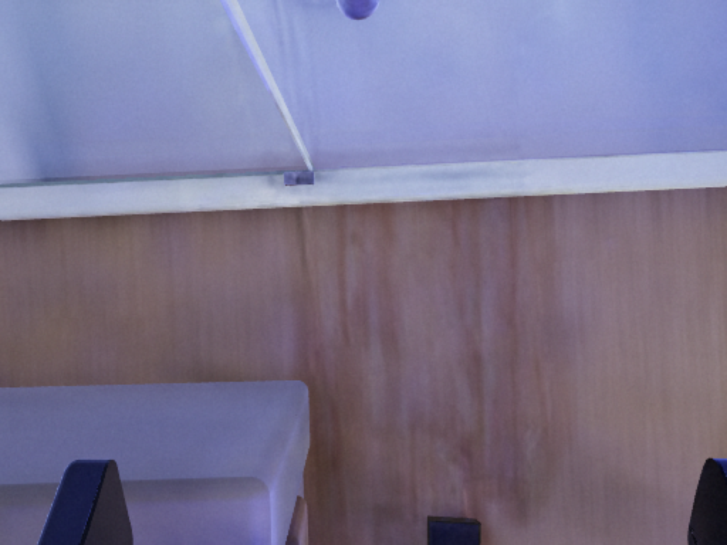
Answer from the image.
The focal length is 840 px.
Q: How far does the camera sit from the point at column 237, row 176 in m?
A: 1.33 m
Q: Depth comparison between the point at column 658, row 335 and the point at column 168, row 524: which is farther?
A: the point at column 658, row 335
Q: which one closer to camera, the point at column 104, row 417 or the point at column 317, row 182?
A: the point at column 104, row 417
Q: What's the length of the vector from the point at column 317, row 182 to the point at column 509, row 334 in m?
A: 0.40 m
Q: What's the z-distance of the point at column 533, row 215 from the camera in m?
A: 1.37 m
